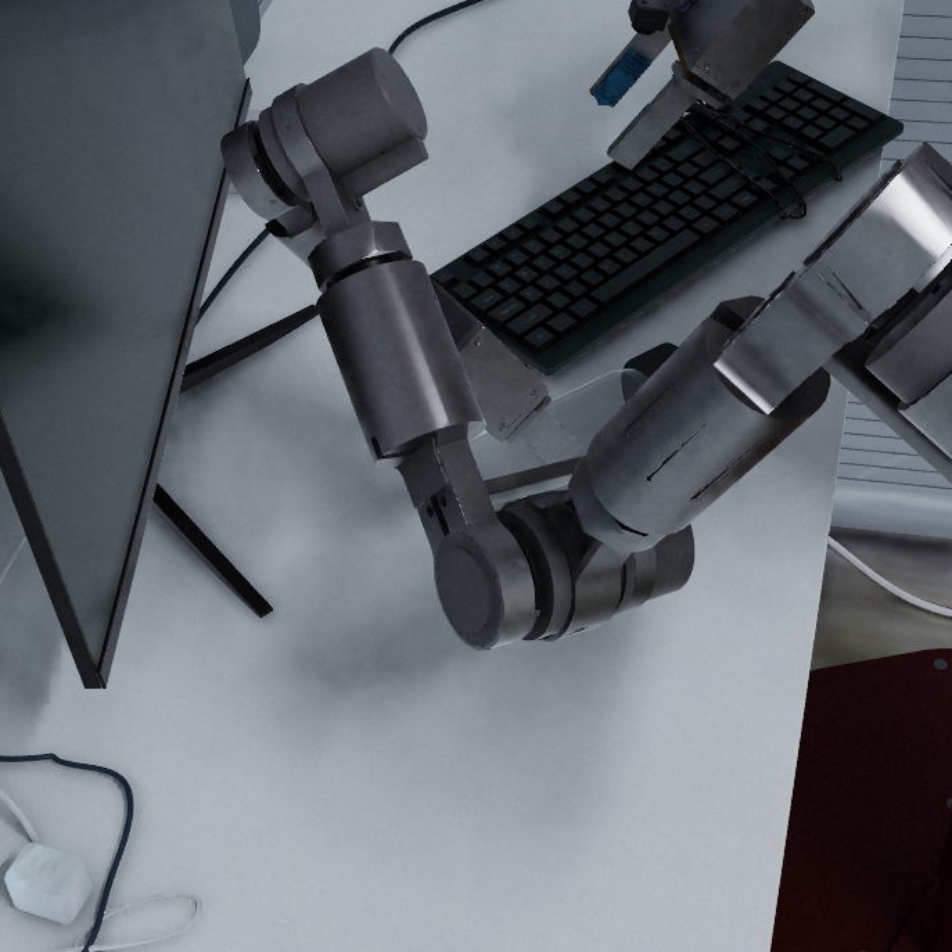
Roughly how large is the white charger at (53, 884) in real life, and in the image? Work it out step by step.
Actual size ≈ 4.7 cm
Endpoints: (8, 869), (88, 896)
Size in pixels = sqrt((88 - 8)^2 + (896 - 869)^2) = 84 px
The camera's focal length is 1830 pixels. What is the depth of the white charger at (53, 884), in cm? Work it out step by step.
Distance from the camera = focal length * actual size / size in pixels = 1830 * 4.7 / 84 = 102.4 cm
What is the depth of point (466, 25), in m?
1.750
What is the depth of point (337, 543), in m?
1.232
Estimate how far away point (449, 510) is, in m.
0.900
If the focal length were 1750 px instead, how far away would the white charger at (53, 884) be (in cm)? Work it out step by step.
Distance from the camera = focal length * actual size / size in pixels = 1750 * 4.7 / 84 = 97.9 cm
